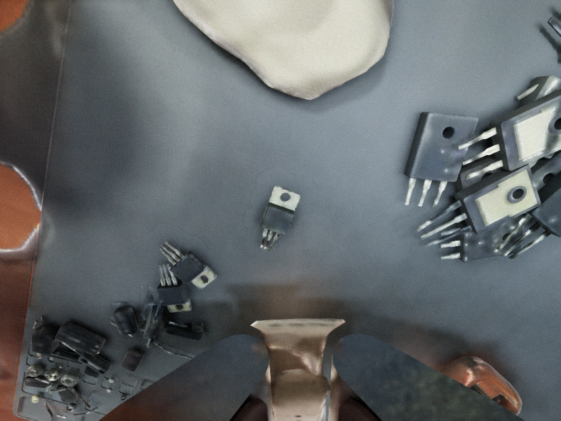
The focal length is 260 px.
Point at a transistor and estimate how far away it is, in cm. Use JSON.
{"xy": [151, 326], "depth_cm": 10.5}
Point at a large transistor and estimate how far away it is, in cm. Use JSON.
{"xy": [433, 147], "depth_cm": 8.1}
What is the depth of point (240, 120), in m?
0.084
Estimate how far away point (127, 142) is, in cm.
8.7
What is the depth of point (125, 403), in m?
0.071
